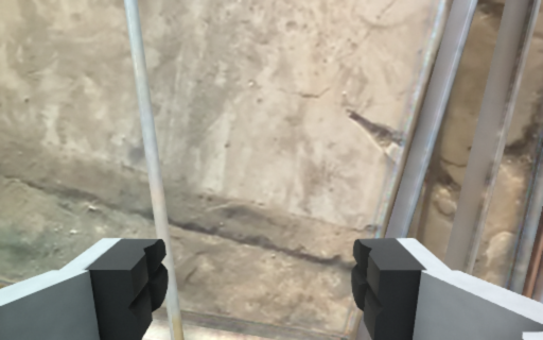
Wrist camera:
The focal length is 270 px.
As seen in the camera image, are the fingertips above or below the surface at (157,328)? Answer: Above
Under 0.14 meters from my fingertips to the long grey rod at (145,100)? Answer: No
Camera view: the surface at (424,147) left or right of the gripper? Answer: right
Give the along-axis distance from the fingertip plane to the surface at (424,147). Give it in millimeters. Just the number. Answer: 186
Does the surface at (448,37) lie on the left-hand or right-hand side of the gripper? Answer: right
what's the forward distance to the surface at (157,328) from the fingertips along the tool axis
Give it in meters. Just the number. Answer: 0.164
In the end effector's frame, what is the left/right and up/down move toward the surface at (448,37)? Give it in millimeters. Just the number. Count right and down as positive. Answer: 172, -110
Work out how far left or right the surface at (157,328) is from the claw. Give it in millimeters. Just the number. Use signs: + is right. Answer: -111
